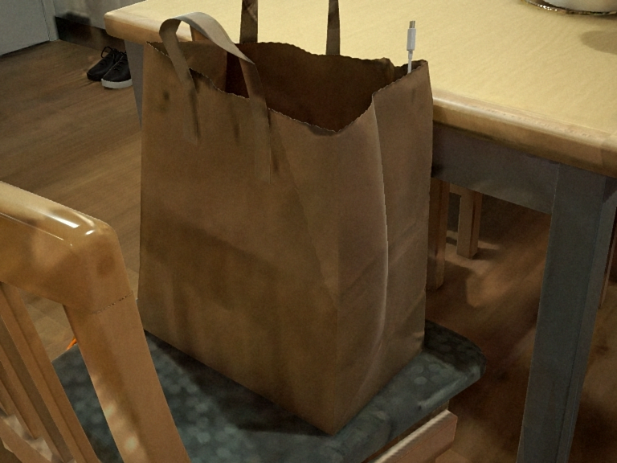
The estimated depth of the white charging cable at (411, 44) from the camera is thirty inches.
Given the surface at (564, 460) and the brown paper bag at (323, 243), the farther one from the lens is the surface at (564, 460).
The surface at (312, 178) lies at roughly twenty-seven inches from the camera.
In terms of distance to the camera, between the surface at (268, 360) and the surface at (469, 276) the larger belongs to the surface at (469, 276).
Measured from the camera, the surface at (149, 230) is thirty-six inches away.
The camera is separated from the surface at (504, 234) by eighty inches.
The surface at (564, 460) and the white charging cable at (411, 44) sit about twenty-three inches from each other.
